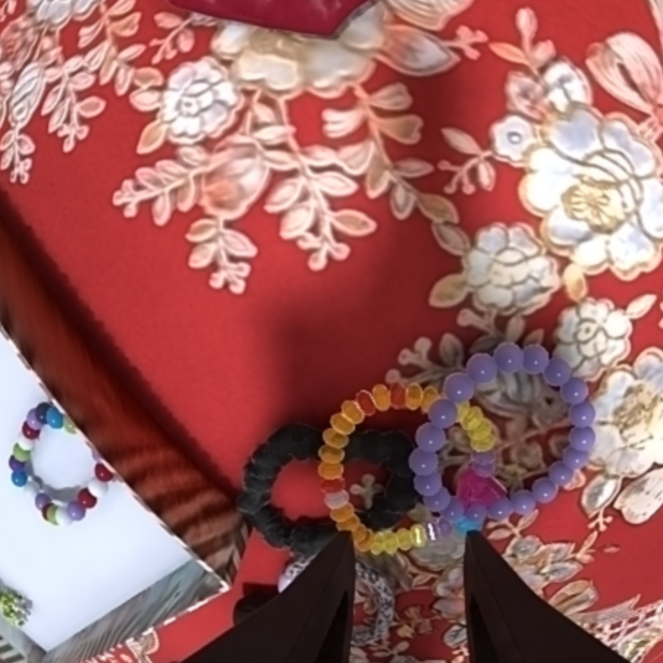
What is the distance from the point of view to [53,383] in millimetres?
129

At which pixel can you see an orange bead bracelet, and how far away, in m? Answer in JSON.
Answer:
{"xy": [480, 481], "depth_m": 0.142}

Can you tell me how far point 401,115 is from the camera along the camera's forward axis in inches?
4.83

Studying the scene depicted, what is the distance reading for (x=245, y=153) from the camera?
13.4 cm

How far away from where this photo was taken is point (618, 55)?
102mm

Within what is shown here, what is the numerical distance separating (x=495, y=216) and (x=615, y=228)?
0.040 meters

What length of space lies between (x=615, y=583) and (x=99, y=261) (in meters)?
0.268

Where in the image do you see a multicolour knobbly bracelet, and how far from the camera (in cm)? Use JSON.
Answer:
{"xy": [8, 602], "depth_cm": 23.4}

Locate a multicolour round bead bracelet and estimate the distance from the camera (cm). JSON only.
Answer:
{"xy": [56, 511], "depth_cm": 16.9}

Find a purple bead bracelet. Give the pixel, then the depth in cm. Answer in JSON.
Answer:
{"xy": [424, 465], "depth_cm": 13.5}

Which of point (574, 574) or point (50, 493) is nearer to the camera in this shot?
point (574, 574)

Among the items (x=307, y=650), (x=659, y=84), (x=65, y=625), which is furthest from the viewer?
(x=65, y=625)

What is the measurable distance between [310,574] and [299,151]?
116 millimetres

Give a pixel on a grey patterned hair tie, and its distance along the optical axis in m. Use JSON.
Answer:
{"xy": [380, 631], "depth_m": 0.176}

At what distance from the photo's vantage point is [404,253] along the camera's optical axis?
13.4 cm

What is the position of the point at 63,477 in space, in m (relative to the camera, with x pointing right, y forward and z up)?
(-0.138, 0.188, -0.065)

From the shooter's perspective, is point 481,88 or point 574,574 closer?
point 481,88

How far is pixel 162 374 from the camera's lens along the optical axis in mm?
162

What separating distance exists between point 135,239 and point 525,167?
132 mm

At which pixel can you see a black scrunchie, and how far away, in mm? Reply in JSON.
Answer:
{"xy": [255, 503], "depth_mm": 159}

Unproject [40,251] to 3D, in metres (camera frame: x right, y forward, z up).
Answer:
(-0.122, 0.157, 0.037)

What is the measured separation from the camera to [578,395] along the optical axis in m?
0.125

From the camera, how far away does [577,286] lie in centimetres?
12.6
